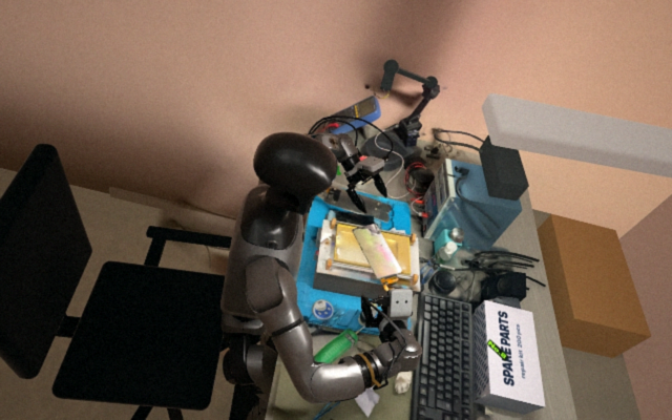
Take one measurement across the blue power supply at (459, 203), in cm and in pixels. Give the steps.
Actual size ~ 27.9 cm
Edge pixels: (424, 196), (517, 215)
Apparent size = sqrt((517 - 424)**2 + (215 - 196)**2) = 95 px
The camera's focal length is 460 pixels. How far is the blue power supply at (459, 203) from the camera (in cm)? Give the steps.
Distance from the camera = focal length * actual size / apparent size = 460 * 27.9 / 95 = 135.1 cm
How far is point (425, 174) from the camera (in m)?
1.50
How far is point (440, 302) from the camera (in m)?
1.21
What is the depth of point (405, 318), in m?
0.95
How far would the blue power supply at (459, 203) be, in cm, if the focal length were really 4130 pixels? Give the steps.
Distance from the camera = focal length * actual size / apparent size = 4130 * 27.9 / 95 = 1212.9 cm
